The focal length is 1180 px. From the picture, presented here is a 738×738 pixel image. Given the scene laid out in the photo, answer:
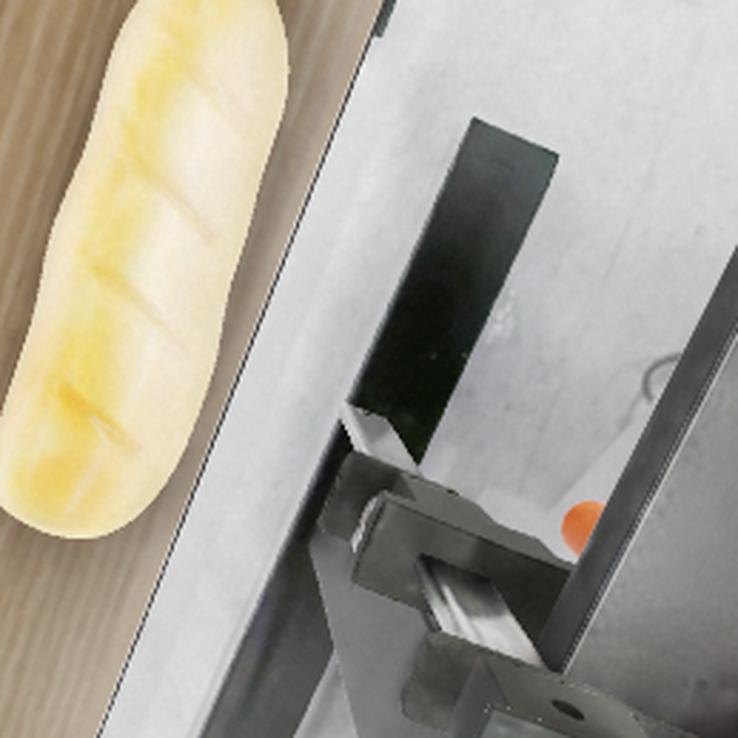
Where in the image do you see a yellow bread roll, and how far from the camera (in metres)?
[146,312], 0.185 metres

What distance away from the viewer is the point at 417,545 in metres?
0.271

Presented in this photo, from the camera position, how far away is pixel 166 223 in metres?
0.184

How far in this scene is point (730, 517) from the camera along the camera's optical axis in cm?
22.6

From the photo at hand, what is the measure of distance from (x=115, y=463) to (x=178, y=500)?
1.10 inches

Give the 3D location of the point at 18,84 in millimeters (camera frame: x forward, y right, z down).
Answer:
(201, -61, -49)

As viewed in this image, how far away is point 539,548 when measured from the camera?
287 millimetres

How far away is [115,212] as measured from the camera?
18.4 centimetres

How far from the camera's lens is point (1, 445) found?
19.4 cm

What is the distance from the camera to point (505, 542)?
0.912ft

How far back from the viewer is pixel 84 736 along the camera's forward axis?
0.223 metres

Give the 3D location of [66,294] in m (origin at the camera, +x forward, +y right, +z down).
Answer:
(0.186, -0.049, -0.012)
